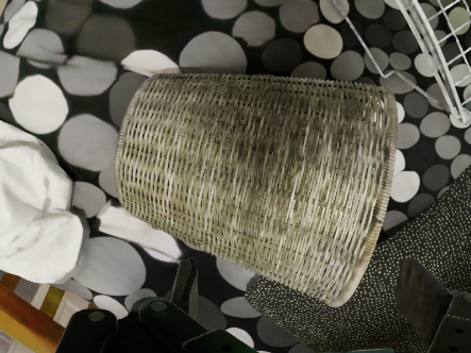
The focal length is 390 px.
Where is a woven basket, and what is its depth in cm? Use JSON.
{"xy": [288, 227], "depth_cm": 35.3}
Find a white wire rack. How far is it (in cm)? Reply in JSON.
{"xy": [444, 72], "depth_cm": 35.6}
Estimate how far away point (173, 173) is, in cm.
38.6
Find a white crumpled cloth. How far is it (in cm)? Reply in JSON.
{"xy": [4, 173], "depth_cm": 48.6}
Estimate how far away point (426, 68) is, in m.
0.521
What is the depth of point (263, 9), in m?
0.470
